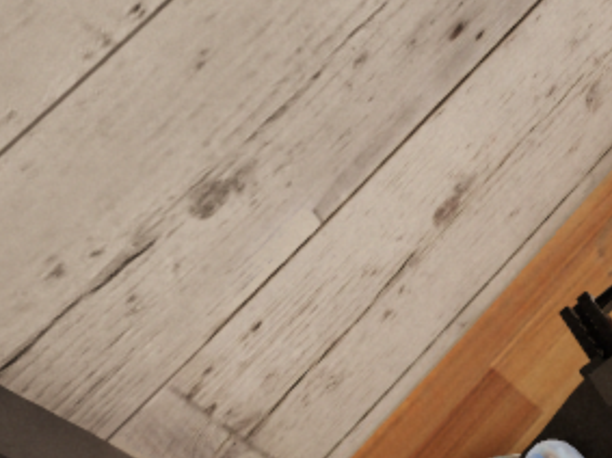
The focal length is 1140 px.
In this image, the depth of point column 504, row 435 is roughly 17 inches.
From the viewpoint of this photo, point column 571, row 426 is 12 inches away.
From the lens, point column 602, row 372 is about 12 inches away.
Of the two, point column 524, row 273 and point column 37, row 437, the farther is point column 524, row 273.
